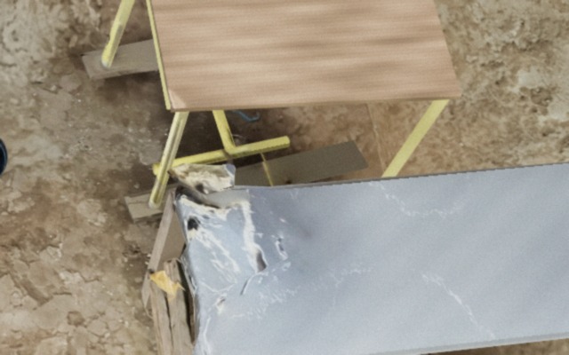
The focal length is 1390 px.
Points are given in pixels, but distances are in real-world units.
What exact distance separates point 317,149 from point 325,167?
4.8cm

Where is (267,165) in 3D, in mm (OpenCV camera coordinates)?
(-40, -27, 3183)

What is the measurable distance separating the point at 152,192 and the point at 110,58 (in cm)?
35.2

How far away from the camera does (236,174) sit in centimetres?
315.0

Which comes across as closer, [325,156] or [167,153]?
[167,153]

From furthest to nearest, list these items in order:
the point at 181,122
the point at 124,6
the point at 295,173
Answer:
the point at 295,173 → the point at 124,6 → the point at 181,122

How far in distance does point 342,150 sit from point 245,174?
25.1 centimetres

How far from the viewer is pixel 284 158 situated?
320.4cm

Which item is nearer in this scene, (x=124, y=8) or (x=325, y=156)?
(x=124, y=8)

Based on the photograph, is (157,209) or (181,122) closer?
(181,122)

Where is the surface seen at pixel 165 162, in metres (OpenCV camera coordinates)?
(-0.246, -0.030, 2.882)

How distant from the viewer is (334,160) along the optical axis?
10.621 ft

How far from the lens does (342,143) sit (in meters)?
3.265

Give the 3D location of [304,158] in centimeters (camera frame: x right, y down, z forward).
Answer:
(4.6, -4.4, 321.8)

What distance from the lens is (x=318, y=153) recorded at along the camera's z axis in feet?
10.614

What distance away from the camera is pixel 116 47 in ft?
10.228

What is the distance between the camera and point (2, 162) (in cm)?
296.3

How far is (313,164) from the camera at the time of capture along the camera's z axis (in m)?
3.216

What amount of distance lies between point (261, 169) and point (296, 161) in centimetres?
8.8

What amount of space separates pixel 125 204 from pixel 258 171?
31.9 cm

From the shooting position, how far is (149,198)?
3064 millimetres

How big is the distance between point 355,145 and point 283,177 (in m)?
0.207

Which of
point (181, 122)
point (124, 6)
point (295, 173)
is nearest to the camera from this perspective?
point (181, 122)
